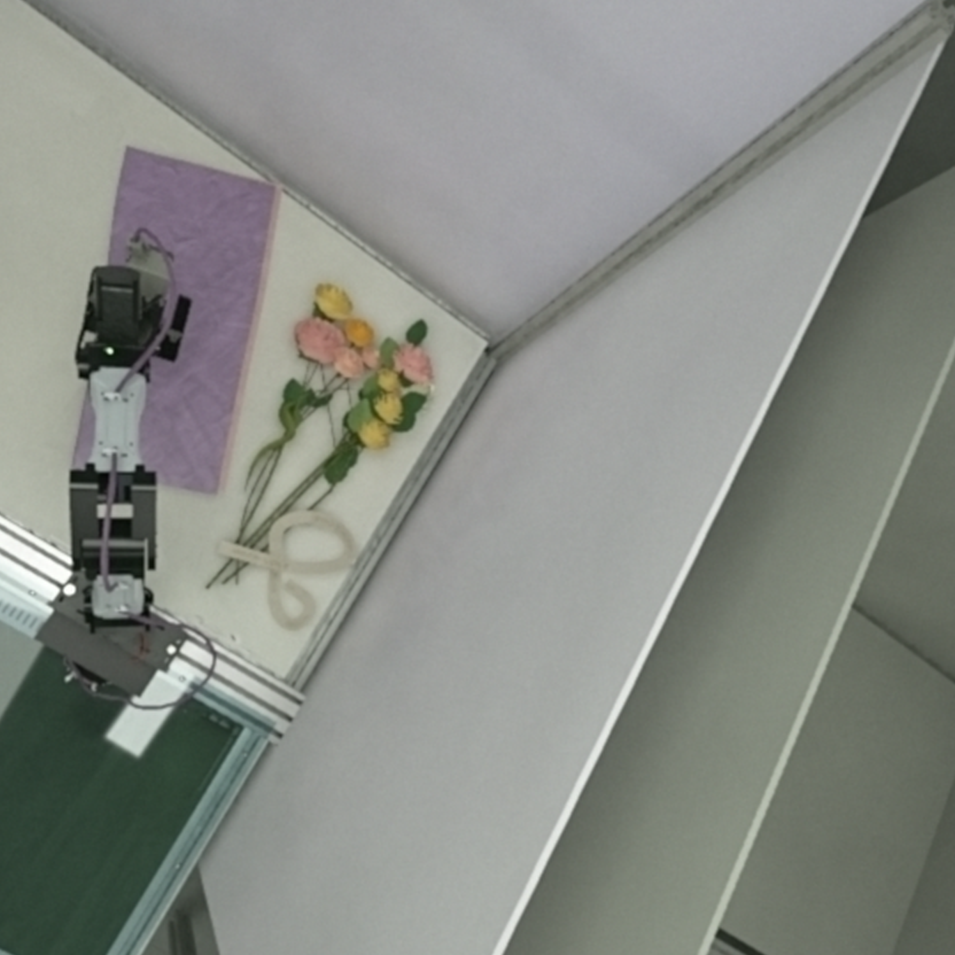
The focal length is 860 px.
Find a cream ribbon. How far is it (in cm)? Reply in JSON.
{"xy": [291, 587], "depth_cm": 142.0}
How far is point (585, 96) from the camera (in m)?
1.022
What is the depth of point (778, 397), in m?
0.909
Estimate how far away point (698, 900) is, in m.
0.593
